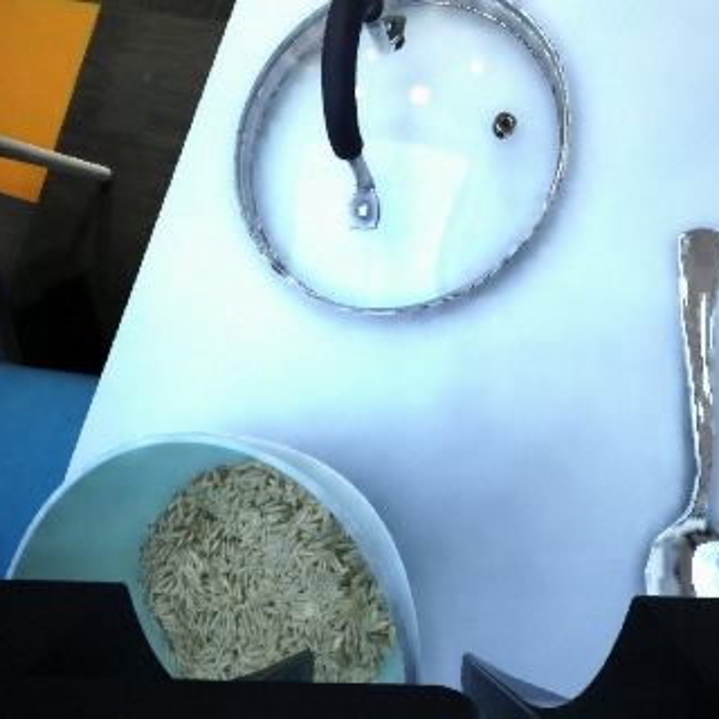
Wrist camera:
To reach the light blue bowl at [140, 475], the hand has to go left.
The gripper is lined up with the silver spoon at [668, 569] once it moves 11.4 centimetres to the right and 1.4 centimetres up.
The approach-axis offset between the TCP and the rice grains is 3.3 centimetres.
Ignoring sideways offset, the silver spoon is ahead of the fingertips along the approach axis by 2.6 centimetres.
Pointing the fingers straight at the glass pot lid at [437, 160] calls for a shift of 2.0 centimetres to the right and 18.1 centimetres up.
